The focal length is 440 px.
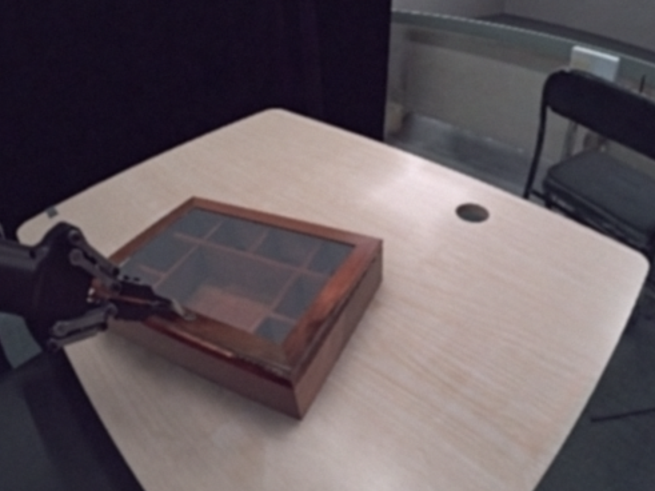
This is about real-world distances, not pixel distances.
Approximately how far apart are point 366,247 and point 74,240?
0.909ft

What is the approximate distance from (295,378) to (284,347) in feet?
0.09

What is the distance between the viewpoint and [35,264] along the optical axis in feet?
0.81

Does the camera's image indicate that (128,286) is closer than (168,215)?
Yes

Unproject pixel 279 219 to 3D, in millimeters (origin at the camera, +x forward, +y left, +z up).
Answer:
(498, 54, 29)

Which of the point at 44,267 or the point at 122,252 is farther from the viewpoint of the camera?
the point at 122,252

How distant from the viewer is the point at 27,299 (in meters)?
0.24

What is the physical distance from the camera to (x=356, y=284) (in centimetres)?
41.9

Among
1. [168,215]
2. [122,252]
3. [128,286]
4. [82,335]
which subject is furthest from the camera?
[168,215]

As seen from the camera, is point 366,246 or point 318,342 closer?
point 318,342

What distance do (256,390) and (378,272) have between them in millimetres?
183

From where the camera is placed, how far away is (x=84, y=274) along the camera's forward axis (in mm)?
284

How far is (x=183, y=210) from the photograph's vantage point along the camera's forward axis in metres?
0.53

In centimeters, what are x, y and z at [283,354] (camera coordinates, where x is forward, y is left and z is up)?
(33.1, 3.4, -8.3)

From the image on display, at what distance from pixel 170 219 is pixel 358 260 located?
9.31 inches

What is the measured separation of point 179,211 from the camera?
524mm

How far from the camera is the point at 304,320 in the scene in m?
0.36

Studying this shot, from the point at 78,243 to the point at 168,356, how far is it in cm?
18.0

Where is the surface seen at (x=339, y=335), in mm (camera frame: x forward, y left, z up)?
(399, -11, -82)

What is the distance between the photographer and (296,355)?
33.0 centimetres

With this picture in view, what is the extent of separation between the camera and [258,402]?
37.6 centimetres

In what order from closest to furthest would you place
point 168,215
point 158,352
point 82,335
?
point 82,335 → point 158,352 → point 168,215

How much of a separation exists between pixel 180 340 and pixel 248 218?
6.98 inches
